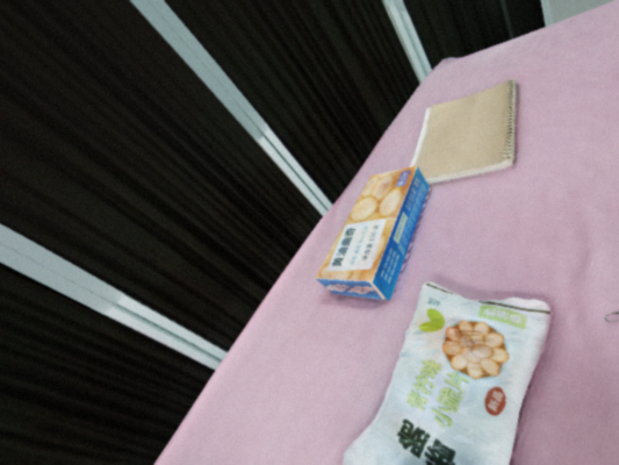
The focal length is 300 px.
the white green snack bag near (475, 358) range from camera: 237 millimeters
Euclidean the brown spiral notebook near (452, 145)–the blue orange biscuit box near (348, 260): 265 millimeters
the brown spiral notebook near (452, 145) distance to camera: 474 millimeters
